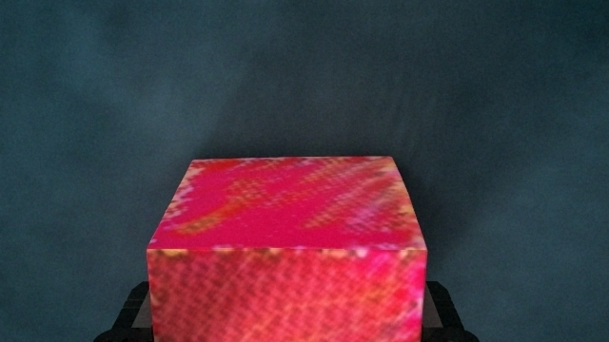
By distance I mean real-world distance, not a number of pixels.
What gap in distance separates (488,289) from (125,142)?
139mm

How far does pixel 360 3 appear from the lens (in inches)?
7.91

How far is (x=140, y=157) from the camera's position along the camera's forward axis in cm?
21.7

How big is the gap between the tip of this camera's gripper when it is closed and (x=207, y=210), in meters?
0.043

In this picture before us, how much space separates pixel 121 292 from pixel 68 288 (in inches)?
0.75

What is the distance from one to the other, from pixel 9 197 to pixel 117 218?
0.122 feet

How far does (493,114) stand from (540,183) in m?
0.031

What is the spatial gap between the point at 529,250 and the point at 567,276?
0.018 m

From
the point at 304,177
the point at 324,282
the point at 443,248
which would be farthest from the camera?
the point at 443,248

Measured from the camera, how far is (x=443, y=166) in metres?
0.219

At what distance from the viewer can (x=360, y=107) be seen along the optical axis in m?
0.212

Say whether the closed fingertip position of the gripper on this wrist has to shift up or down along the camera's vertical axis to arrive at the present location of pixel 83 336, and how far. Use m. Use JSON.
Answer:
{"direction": "down", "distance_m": 0.024}

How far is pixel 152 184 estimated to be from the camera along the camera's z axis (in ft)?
0.724

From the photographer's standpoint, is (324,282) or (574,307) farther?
(574,307)

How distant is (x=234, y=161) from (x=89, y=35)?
0.199ft

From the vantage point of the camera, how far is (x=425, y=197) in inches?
8.76

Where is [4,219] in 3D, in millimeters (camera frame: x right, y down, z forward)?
(-105, 17, 225)

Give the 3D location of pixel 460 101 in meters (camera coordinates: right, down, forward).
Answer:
(0.051, -0.023, 0.211)

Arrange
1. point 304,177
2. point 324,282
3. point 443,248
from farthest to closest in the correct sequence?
point 443,248 > point 304,177 > point 324,282

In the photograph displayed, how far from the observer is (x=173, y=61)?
0.207 meters

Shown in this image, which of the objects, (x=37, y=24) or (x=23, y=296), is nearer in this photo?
(x=37, y=24)

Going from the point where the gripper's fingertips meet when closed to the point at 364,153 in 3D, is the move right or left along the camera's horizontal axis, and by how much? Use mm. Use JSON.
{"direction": "right", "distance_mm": 25}

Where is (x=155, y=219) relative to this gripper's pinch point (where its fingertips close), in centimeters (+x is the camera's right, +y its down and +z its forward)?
(-4.8, -2.1, 2.5)

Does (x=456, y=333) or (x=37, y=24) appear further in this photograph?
(x=37, y=24)

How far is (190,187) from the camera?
19.1cm

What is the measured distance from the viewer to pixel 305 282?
155 millimetres

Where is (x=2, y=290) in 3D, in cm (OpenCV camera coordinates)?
(-11.0, 4.3, 23.4)
